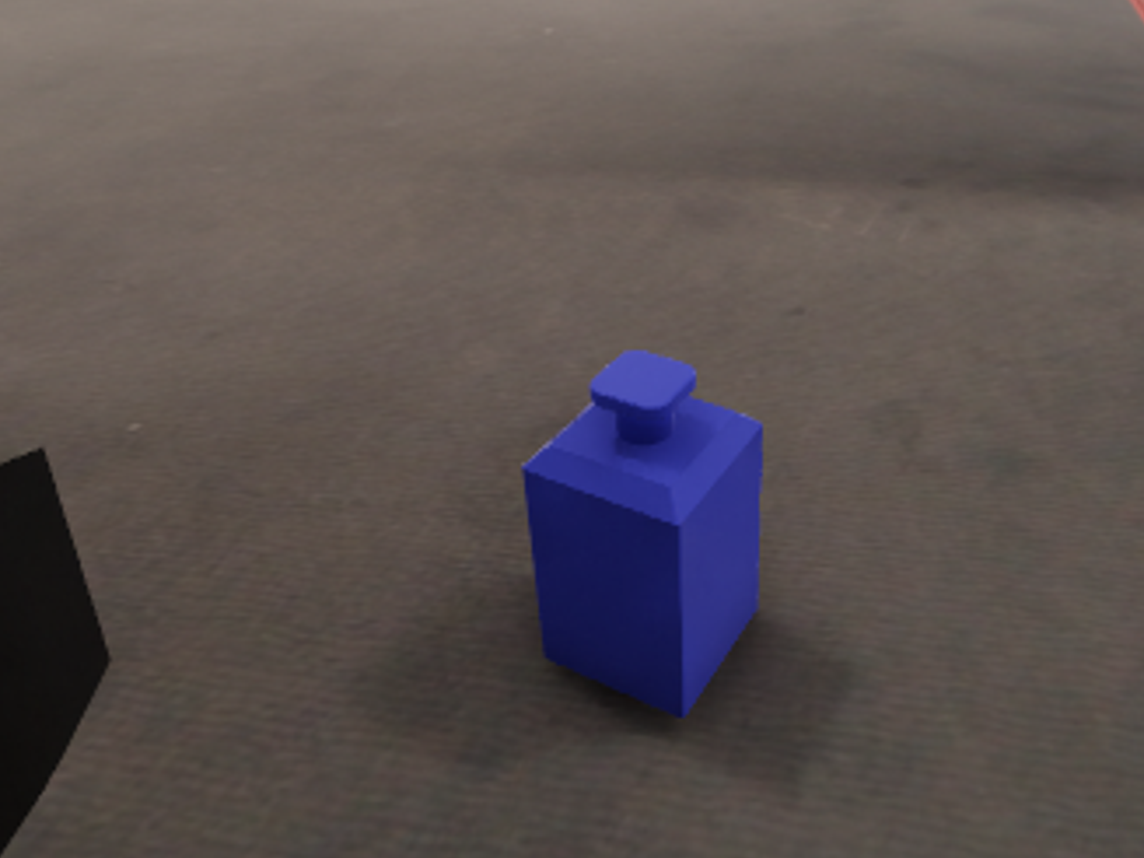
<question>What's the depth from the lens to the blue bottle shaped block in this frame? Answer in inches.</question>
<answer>10.1</answer>
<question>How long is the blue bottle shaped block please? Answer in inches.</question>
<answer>3.7</answer>
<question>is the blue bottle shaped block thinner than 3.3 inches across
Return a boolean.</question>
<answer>true</answer>
